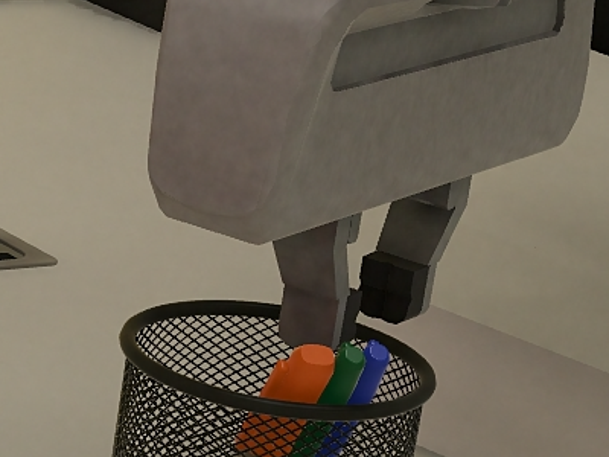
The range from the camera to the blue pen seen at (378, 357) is 31.3 inches.
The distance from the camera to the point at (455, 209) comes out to 35.1 inches.
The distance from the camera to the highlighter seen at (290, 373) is 31.4 inches.
